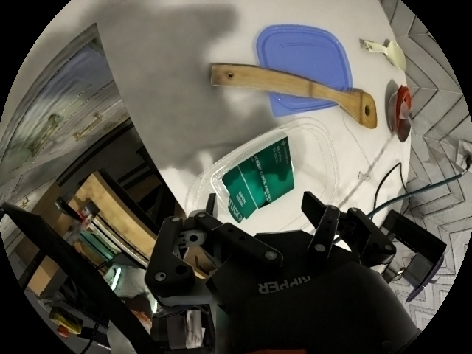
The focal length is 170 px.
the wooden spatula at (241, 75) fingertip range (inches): 4.9
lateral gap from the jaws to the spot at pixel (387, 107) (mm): right: 317
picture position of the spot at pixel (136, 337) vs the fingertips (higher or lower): lower
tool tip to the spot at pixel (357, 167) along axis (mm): 86
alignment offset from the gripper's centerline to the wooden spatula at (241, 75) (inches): left: 0.7 / up: 4.8
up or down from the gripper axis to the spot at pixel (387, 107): up
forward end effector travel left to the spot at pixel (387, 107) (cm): 10.7
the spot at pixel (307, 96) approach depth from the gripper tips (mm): 37
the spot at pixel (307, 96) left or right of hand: right
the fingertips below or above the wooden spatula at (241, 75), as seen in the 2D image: below
